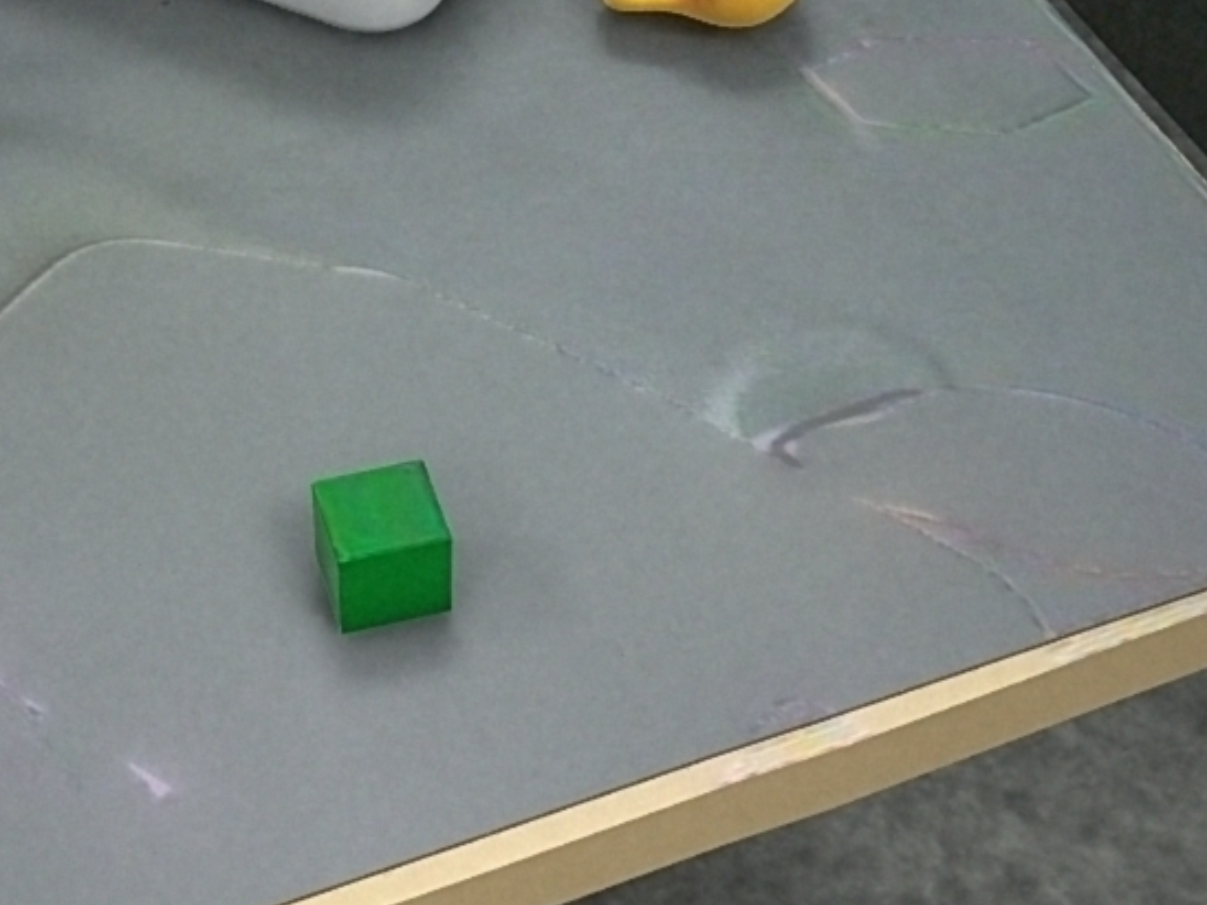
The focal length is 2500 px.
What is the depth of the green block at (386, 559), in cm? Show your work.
True size ≈ 5.4 cm
Endpoints: (367, 471), (399, 620)
Apparent size = √((399 − 367)² + (620 − 471)²) = 152 px
Depth = focal length × true size / apparent size = 2500 × 5.4 / 152 = 88.8 cm
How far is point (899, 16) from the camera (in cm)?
110.3
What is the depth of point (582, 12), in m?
1.102
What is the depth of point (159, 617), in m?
0.899
